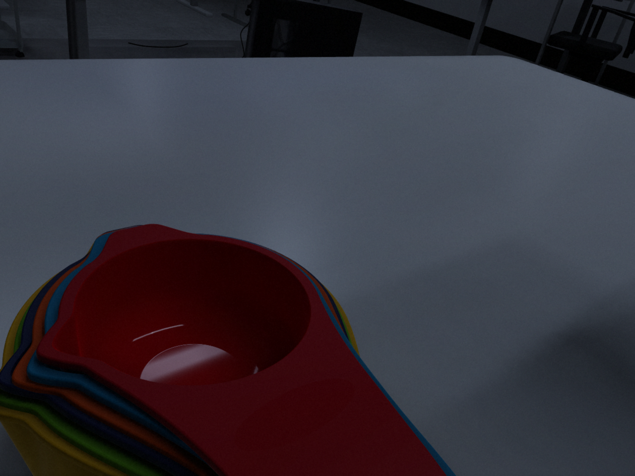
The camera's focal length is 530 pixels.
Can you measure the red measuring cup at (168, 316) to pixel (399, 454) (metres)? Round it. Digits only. 0.08
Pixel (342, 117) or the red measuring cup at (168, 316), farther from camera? pixel (342, 117)
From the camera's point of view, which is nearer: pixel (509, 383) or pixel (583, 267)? pixel (509, 383)
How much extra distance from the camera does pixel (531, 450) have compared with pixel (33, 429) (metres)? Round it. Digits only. 0.08
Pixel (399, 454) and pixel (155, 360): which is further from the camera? pixel (155, 360)
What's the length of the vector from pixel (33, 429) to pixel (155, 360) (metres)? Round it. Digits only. 0.04
